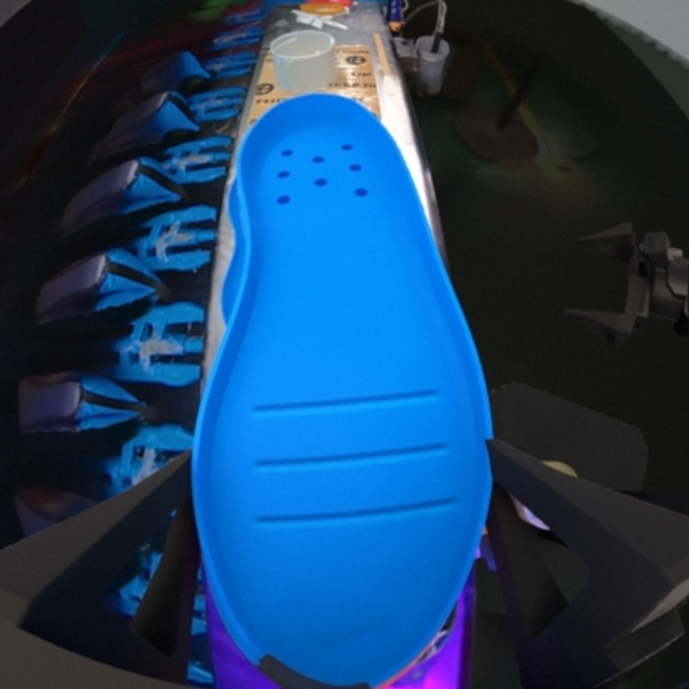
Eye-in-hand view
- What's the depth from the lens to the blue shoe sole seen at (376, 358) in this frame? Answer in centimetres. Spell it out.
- Twelve centimetres.
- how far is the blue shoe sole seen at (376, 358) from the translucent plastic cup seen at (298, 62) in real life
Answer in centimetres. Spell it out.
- Forty-seven centimetres.
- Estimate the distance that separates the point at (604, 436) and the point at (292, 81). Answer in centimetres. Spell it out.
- One hundred twelve centimetres.
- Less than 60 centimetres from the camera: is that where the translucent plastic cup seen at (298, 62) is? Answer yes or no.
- Yes.
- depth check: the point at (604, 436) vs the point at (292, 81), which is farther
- The point at (604, 436).
